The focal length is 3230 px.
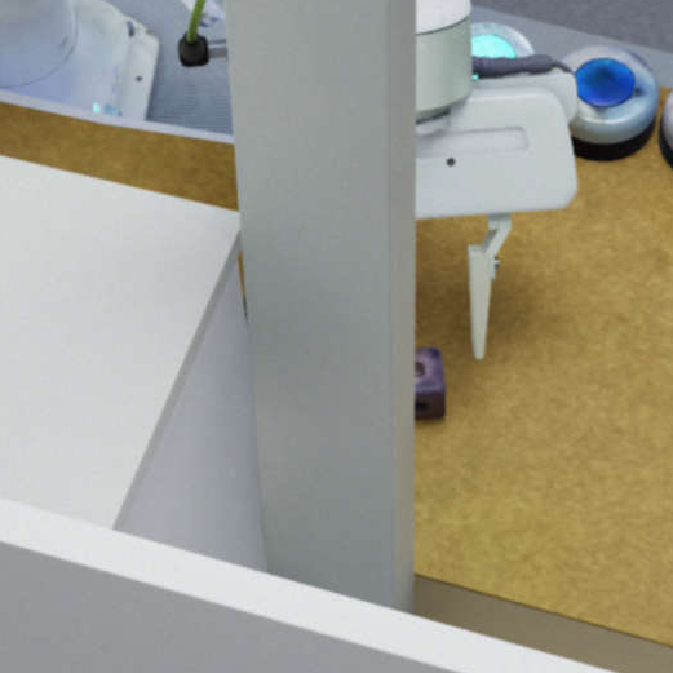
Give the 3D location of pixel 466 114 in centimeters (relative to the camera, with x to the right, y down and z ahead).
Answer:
(7.7, -13.0, 189.9)

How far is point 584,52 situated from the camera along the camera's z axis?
2128mm

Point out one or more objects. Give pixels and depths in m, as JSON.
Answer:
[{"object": "blue button lens", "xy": [611, 88], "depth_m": 2.107}]

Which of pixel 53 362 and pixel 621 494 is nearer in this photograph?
pixel 53 362

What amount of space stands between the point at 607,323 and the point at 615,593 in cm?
19.8

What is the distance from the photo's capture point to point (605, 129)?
2.097 meters

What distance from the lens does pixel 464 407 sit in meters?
2.019

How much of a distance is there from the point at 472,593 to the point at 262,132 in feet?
1.745

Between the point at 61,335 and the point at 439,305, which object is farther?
the point at 439,305

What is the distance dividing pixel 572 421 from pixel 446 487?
0.303ft

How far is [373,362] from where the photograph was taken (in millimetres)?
1636

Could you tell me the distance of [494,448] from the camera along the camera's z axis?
200.0cm

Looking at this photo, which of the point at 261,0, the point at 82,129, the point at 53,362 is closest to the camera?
the point at 261,0

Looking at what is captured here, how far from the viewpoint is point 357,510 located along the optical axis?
5.785 feet

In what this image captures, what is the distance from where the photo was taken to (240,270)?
7.730 ft

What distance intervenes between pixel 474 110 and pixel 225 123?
792 mm

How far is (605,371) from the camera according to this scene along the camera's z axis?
2.031 m

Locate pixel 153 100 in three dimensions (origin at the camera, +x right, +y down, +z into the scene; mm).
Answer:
(-152, -196, 2686)
